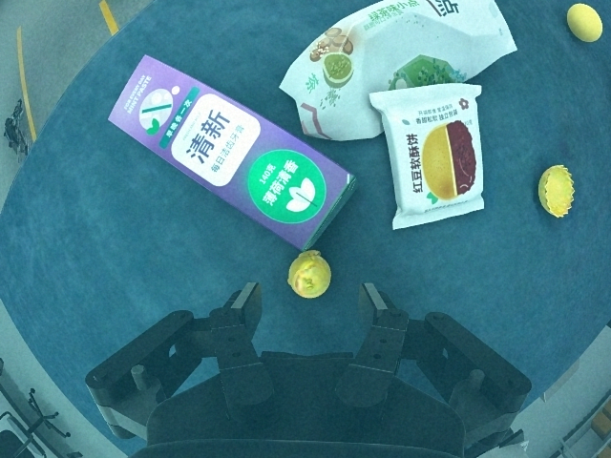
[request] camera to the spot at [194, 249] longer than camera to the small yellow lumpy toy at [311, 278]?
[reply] yes
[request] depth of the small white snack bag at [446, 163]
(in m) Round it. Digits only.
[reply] 0.16
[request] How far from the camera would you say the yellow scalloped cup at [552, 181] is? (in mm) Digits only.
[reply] 179
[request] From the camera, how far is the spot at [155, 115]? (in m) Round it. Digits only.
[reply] 0.15
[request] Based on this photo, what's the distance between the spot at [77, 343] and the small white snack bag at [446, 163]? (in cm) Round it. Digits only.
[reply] 43
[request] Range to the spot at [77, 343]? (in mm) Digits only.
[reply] 231
